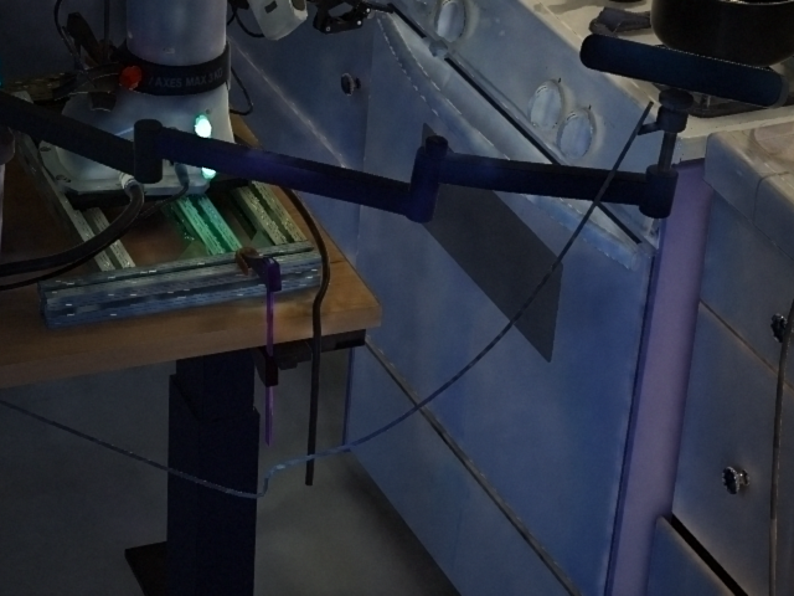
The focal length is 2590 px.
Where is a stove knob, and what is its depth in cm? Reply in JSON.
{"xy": [542, 111], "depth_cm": 305.1}
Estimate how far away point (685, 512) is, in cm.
307.4
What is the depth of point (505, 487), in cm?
334.5
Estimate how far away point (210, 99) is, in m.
2.88
